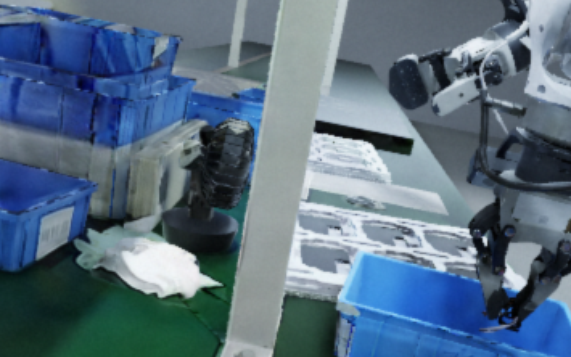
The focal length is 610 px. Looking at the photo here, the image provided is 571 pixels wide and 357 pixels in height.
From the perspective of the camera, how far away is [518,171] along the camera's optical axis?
0.47m

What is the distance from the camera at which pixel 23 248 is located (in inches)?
22.73

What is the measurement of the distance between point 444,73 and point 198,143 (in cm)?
28.8

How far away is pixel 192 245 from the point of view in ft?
2.26

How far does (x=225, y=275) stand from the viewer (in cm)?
64.8

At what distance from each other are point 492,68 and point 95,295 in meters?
0.43

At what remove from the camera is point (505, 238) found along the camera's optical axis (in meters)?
0.47

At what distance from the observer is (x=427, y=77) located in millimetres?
699

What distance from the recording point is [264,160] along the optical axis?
1.556ft

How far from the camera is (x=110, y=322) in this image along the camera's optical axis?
1.701 feet

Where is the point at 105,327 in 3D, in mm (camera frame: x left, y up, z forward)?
(149, -124, 510)

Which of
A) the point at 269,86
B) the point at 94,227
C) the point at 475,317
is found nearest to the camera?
the point at 269,86

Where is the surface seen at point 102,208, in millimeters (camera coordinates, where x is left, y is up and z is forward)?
(220, -36, 746)

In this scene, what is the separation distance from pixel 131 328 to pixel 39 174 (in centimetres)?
25.7

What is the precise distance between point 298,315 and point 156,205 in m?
0.24

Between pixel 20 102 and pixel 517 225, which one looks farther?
pixel 20 102

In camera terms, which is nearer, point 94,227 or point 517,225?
point 517,225
